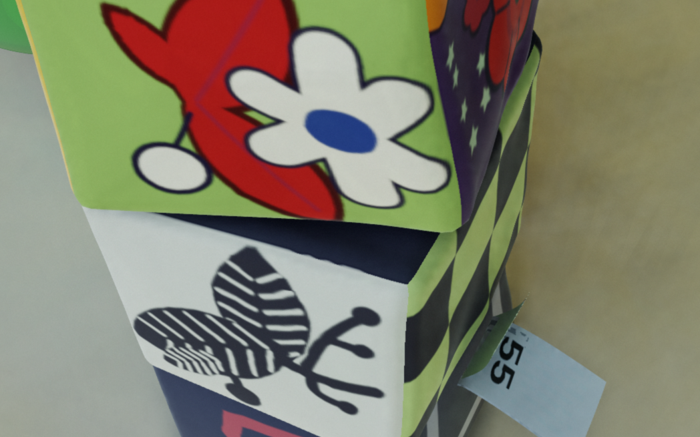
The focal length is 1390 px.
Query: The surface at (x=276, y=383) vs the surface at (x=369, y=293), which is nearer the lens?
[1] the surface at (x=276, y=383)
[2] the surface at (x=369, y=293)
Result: [2] the surface at (x=369, y=293)
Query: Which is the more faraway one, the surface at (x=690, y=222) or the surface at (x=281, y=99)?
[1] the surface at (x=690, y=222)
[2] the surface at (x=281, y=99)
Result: [1] the surface at (x=690, y=222)
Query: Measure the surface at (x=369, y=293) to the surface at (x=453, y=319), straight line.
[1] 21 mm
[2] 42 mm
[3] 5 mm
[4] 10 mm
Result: [2] 42 mm
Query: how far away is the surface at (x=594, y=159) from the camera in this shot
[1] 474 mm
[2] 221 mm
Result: [1] 474 mm
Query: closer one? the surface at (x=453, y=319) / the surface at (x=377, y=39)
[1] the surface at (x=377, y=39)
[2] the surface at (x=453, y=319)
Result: [1] the surface at (x=377, y=39)
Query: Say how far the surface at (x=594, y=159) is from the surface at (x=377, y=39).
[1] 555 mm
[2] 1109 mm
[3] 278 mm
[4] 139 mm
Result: [3] 278 mm
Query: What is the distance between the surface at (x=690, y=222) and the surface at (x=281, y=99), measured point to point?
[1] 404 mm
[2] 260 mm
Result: [2] 260 mm
